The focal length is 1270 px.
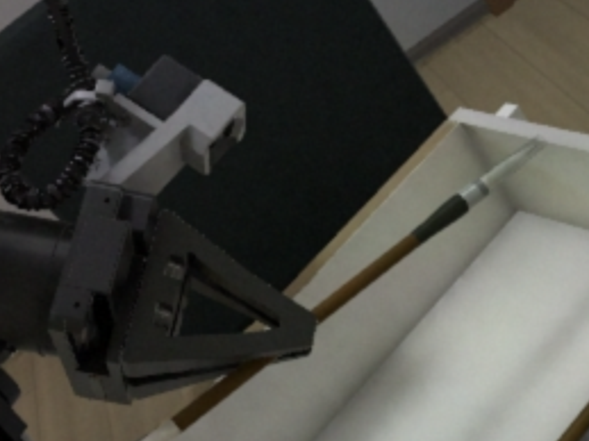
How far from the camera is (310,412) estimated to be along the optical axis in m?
0.669

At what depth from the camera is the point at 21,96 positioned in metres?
1.561

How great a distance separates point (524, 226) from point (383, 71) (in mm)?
1045

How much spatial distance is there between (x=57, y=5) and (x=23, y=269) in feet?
0.393

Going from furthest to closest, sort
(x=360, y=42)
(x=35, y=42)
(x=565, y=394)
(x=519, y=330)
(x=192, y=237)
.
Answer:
1. (x=360, y=42)
2. (x=35, y=42)
3. (x=519, y=330)
4. (x=565, y=394)
5. (x=192, y=237)

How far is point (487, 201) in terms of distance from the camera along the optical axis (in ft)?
2.299

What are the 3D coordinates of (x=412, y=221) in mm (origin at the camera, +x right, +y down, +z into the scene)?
(63, 1, 678)

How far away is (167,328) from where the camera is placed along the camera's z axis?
0.536 metres

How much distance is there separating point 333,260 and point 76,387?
0.153 metres

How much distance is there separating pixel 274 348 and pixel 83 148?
116mm

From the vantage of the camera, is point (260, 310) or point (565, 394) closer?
point (260, 310)

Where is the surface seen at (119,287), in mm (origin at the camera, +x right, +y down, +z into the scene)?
(-69, 27, 517)

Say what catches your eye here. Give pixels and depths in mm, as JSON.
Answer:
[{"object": "brown calligraphy brush", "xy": [333, 303], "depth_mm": 553}]

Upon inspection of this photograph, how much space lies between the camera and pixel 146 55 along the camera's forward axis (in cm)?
159.9

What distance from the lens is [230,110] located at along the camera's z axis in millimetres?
574

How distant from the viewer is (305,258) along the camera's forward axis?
1772 millimetres

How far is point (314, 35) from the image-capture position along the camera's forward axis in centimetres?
167.0

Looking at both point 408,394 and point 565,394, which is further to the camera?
point 408,394
